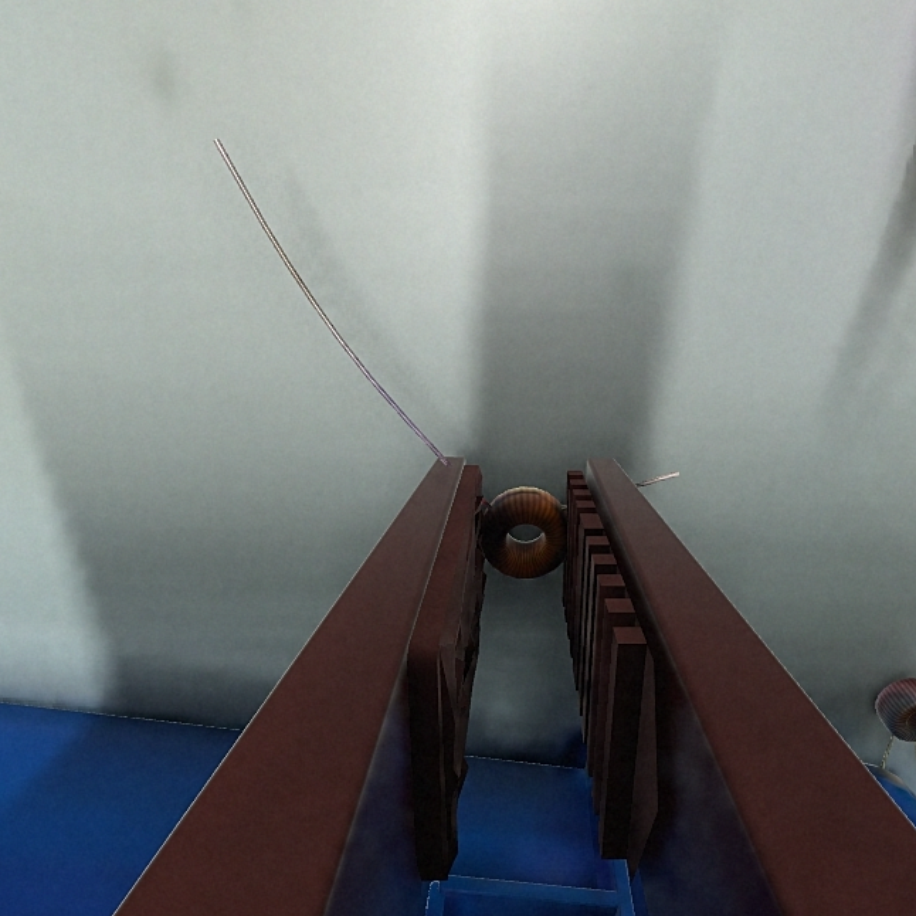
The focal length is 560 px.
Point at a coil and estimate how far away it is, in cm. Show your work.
Position in the image: (535, 508)
Edges: (522, 579), (526, 487)
Apparent span = √((526 − 522)² + (579 − 487)²) = 92 px
Actual span ≈ 1.3 cm
Distance from the camera = focal length × actual span / apparent span = 560 × 1.3 / 92 = 7.9 cm
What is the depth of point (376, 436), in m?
0.09
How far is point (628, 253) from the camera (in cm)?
7.8
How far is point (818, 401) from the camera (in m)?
0.09
